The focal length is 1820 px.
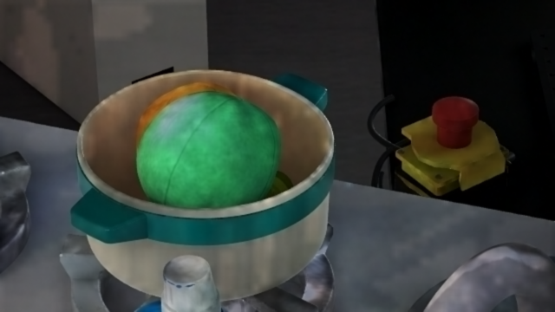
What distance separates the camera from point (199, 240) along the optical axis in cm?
83.1

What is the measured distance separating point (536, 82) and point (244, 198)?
947 millimetres

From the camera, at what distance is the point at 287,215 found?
84.0 centimetres

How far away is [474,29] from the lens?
5.983 feet

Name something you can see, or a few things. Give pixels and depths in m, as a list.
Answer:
- green ball [201, 152]: 0.815 m
- stop button [460, 161]: 1.520 m

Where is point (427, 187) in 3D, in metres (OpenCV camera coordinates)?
(0.126, 0.027, 1.538)

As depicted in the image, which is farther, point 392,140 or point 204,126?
point 392,140

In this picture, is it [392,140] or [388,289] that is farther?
[392,140]

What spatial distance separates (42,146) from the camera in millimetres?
1030

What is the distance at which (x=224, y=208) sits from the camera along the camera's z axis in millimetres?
823

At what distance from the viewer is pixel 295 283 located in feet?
3.016

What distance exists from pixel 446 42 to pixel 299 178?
896 millimetres

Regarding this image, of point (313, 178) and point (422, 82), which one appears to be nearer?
point (313, 178)

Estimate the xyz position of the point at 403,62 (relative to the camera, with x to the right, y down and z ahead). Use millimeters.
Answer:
(123, -91, 1769)

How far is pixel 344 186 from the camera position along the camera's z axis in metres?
0.994

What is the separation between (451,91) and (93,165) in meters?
0.864

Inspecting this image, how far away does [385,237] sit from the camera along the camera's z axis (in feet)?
3.126

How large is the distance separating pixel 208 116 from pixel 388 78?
93.6 centimetres
